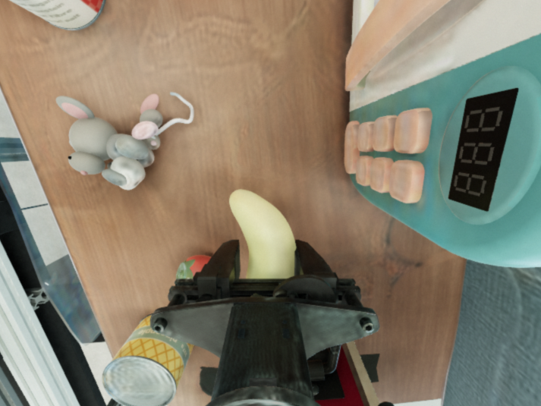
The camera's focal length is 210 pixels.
[request] Distance of the yellow banana at (275, 233) relative to the tin can at (141, 364)?
[reply] 17.5 centimeters
[request] Which one is deeper in the image, the yellow banana at (275, 233) or the tin can at (141, 364)?
[reply] The tin can is deeper.
[request] Which sits further from the lens, the spot at pixel (470, 307) or the spot at pixel (371, 396)?
[reply] Probably the spot at pixel (470, 307).
[request] Hey, which is nearer the camera, the spot at pixel (366, 82) or the spot at pixel (482, 221)?
[reply] the spot at pixel (482, 221)
[request] how far away is the spot at pixel (347, 262) from the camera in this shot
[reply] I'd estimate 21.0 centimeters.
[request] The spot at pixel (489, 354) is how far from the camera?
[reply] The camera is 19.8 centimeters from the spot at pixel (489, 354).
